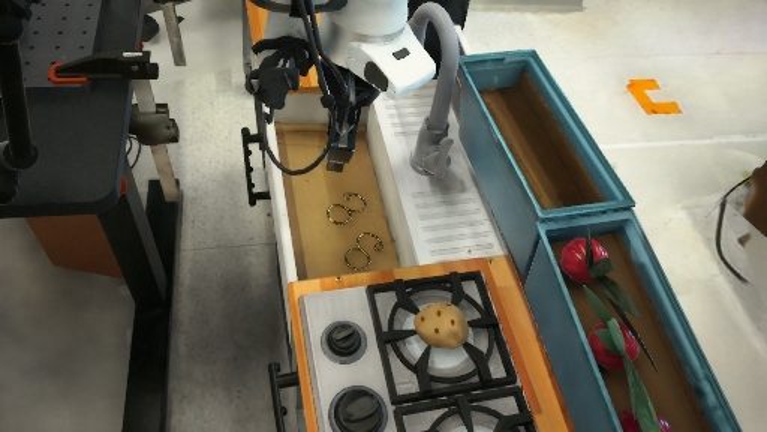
Any idea how wide the brown spotted food is (m)? A rough figure will do. Answer in a sentence.
From the image, the width of the brown spotted food is estimated at 0.05 m.
